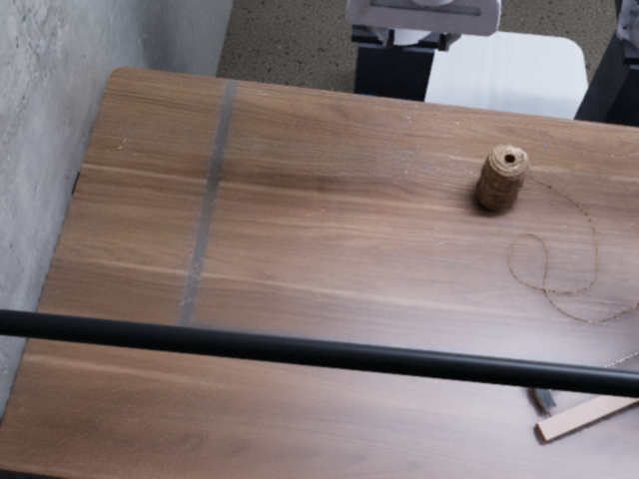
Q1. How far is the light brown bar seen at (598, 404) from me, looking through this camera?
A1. 1.26m

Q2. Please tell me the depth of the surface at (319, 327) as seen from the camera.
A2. 1.32m

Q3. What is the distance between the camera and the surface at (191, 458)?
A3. 1.22m

